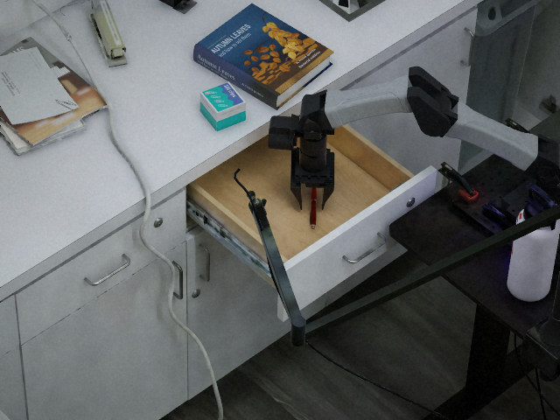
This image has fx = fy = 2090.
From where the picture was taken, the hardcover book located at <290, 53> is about 14.9 ft away.
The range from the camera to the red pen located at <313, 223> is 14.7 ft.
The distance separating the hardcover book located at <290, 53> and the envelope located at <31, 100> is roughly 1.9 ft.
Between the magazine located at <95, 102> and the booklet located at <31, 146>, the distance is 0.6 ft.
